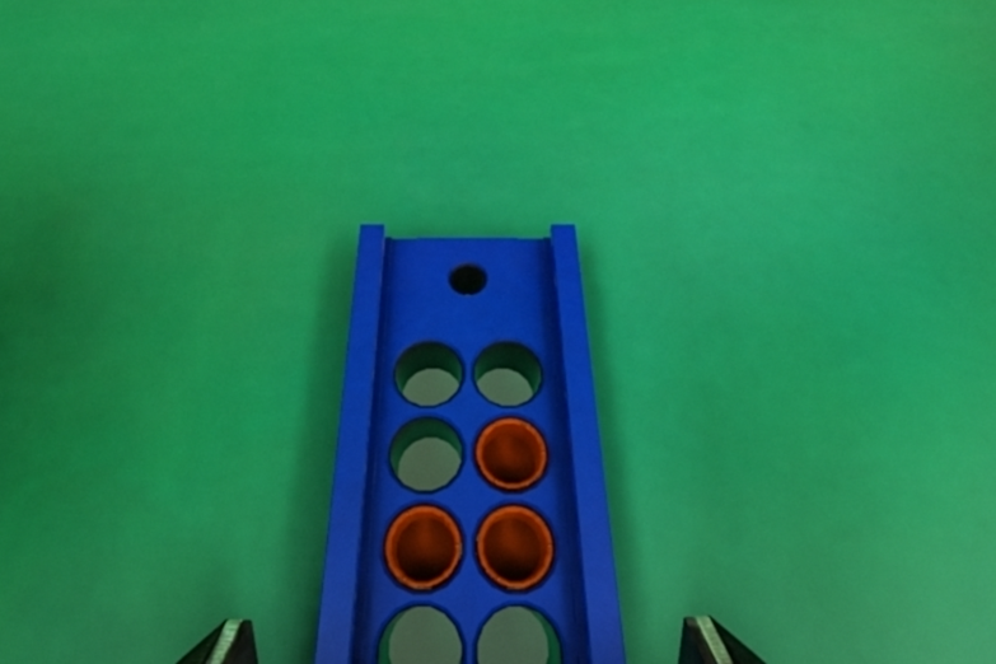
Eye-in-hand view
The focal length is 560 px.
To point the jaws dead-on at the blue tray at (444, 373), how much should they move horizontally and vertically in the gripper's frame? left by 0.7cm, up by 3.7cm
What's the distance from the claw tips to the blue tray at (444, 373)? 6.5cm
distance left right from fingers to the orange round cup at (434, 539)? left by 0.8cm
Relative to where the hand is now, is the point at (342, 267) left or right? left
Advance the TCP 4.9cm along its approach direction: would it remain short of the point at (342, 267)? yes
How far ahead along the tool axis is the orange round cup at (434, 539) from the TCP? 1.4cm
